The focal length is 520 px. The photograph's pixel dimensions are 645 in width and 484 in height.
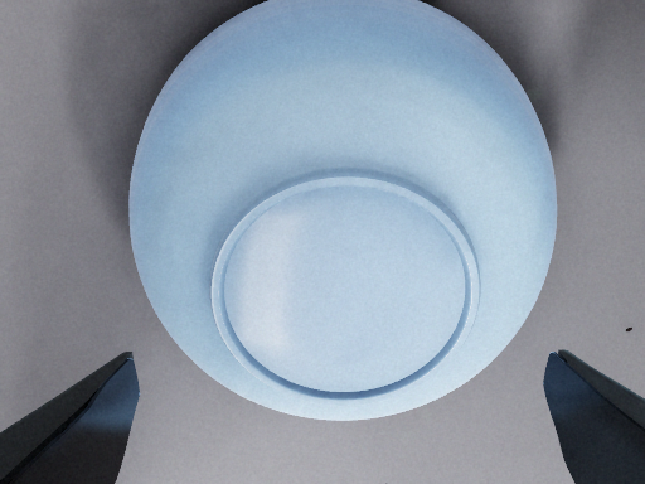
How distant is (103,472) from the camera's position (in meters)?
0.09

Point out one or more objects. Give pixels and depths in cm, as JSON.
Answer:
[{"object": "blue bowl", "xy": [358, 151], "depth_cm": 11.2}]

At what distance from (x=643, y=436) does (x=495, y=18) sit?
118 mm

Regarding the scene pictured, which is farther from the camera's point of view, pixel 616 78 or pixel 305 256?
pixel 616 78

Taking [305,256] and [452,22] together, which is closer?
[305,256]

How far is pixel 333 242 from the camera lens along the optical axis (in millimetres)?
118

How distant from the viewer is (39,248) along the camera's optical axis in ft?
0.60

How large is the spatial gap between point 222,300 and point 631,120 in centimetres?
13.6

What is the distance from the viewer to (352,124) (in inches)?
4.39

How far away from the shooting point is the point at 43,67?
0.16m

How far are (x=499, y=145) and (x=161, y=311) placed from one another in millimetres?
96

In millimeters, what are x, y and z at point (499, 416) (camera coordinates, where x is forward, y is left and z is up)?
(216, -73, -72)

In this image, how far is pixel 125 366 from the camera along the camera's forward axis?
3.84 inches

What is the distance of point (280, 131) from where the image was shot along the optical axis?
0.11 metres

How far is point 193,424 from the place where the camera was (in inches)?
8.62

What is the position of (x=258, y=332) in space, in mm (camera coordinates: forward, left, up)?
(129, 16, -22)

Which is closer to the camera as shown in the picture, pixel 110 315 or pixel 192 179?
pixel 192 179

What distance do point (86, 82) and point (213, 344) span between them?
0.09 m
